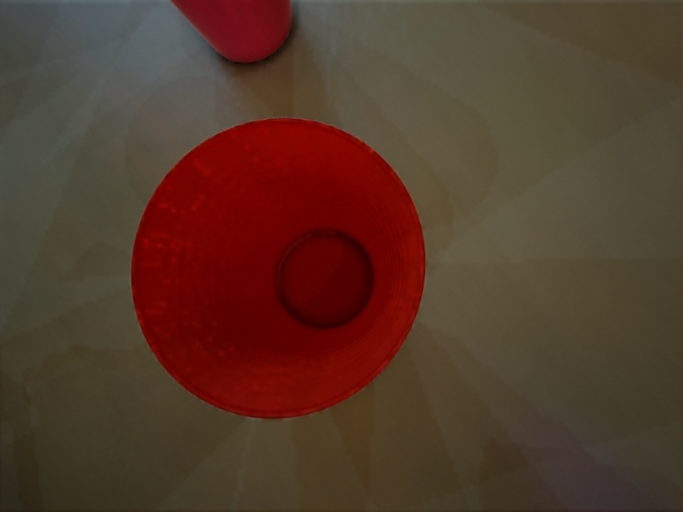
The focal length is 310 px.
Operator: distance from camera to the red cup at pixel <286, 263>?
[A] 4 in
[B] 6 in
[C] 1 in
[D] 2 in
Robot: [B] 6 in
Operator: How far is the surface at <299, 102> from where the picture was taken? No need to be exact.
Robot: 7 in.
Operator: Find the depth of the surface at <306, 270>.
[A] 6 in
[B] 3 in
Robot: [A] 6 in
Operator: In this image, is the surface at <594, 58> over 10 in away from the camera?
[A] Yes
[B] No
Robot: [B] No
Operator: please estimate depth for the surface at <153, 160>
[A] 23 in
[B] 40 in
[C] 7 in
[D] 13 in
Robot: [C] 7 in
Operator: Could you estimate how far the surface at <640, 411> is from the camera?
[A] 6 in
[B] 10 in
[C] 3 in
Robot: [A] 6 in
